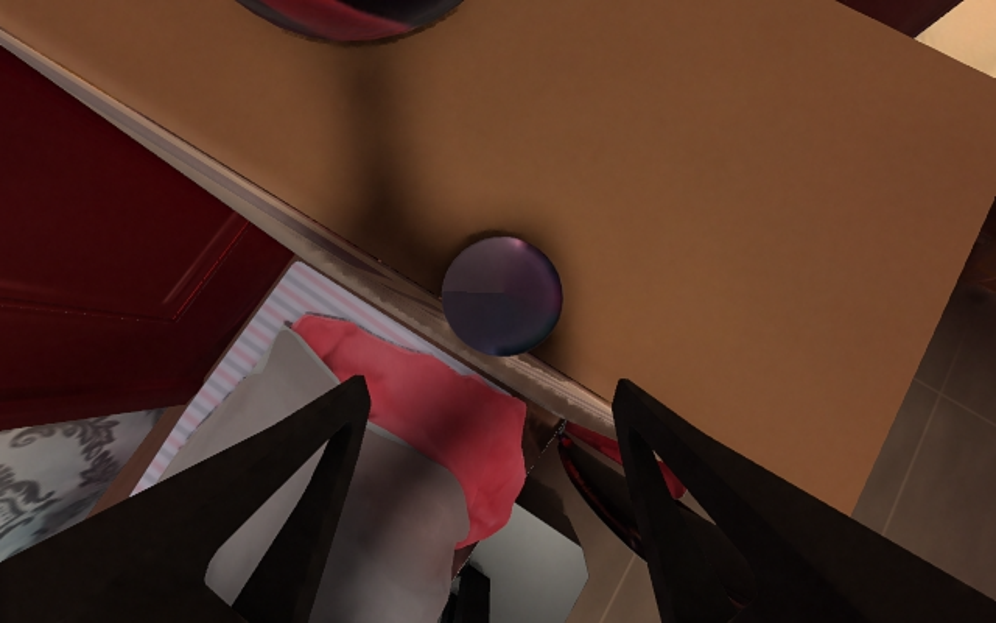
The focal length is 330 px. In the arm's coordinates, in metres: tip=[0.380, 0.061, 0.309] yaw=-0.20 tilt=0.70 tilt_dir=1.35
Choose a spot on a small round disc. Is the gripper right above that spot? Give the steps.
Small round disc: pixel (509, 287)
Where the gripper would land: (493, 367)
Error right in the picture ≈ 0.008 m
Error up in the picture ≈ 0.042 m
Picture right, in the arm's axes = (cos(yaw), sin(yaw)) = (cos(-0.20), sin(-0.20)) = (0.980, -0.199)
Picture up, in the arm's axes = (-sin(yaw), cos(yaw)) = (0.199, 0.980)
Move = error right · picture right + error up · picture up = 0.008 · (0.980, -0.199) + 0.042 · (0.199, 0.980) = (0.016, 0.040) m
Goal = tip + move = (0.380, 0.061) + (0.016, 0.040) = (0.396, 0.101) m
Length of the move = √(0.016² + 0.040²) = 0.043 m
Lined up (within 0.02 m)? 0.043 ≥ 0.02, so no
